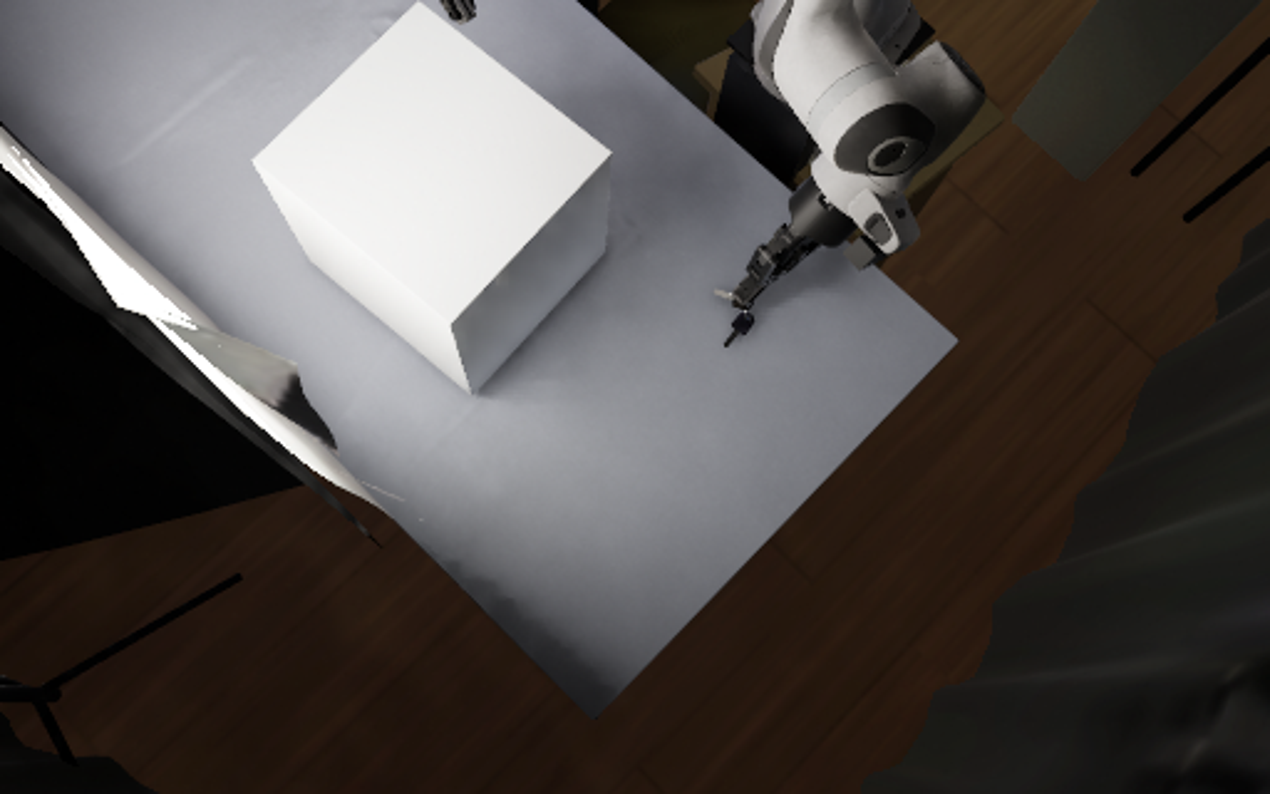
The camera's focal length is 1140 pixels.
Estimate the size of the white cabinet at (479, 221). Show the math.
Actual size ≈ 32.8 cm
Edge pixels: (324, 91), (565, 293)
Size in the image = √((565 - 324)² + (293 - 91)²) = 314 px
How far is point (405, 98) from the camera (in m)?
1.095
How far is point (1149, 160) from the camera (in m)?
2.174
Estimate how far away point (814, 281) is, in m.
1.338
